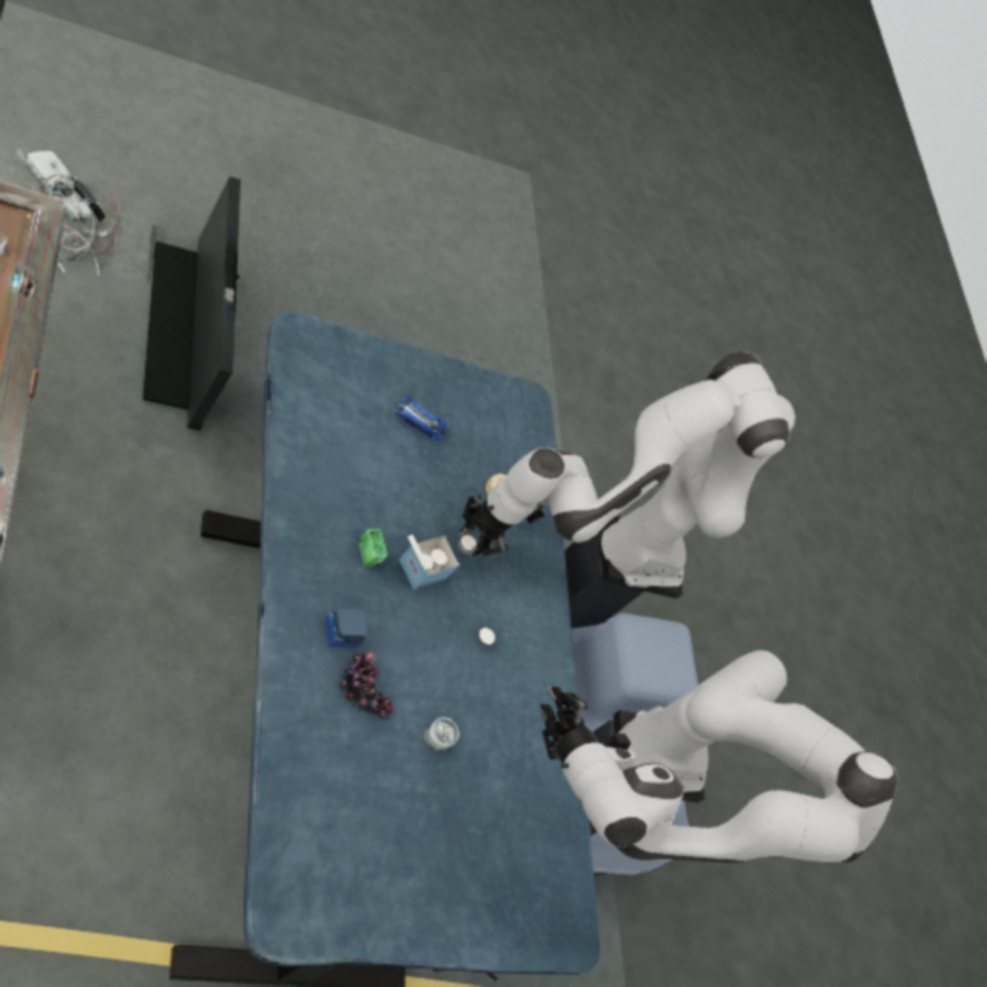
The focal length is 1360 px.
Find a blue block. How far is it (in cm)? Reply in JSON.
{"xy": [344, 634], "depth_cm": 267.7}
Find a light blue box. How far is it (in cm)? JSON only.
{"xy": [409, 565], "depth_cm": 287.0}
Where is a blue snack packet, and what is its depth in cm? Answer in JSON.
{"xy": [420, 414], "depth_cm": 307.9}
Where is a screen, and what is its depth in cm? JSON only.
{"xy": [176, 375], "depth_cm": 378.7}
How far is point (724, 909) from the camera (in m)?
3.797
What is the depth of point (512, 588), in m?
3.008
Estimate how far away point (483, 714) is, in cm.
280.8
